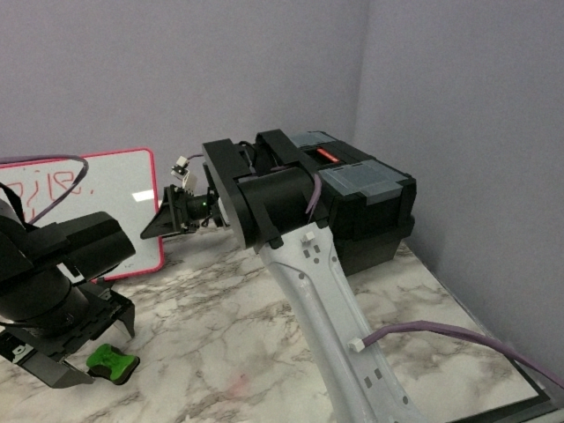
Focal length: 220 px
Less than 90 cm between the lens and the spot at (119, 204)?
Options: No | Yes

Yes

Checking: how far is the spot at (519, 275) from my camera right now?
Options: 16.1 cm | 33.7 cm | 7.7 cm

33.7 cm

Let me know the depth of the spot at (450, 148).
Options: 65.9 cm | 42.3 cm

42.3 cm

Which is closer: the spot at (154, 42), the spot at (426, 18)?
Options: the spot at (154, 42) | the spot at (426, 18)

the spot at (426, 18)

